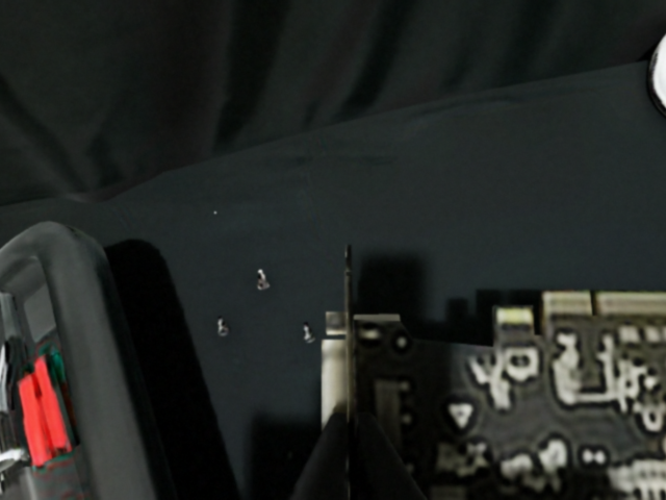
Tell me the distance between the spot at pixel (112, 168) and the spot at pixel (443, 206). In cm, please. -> 15.2 cm
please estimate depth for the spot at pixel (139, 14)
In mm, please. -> 170 mm
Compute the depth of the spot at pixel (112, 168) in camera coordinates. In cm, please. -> 23.4 cm
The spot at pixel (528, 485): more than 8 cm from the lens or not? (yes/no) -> yes
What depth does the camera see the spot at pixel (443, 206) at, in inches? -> 9.3 in
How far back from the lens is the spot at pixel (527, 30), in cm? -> 24.2 cm
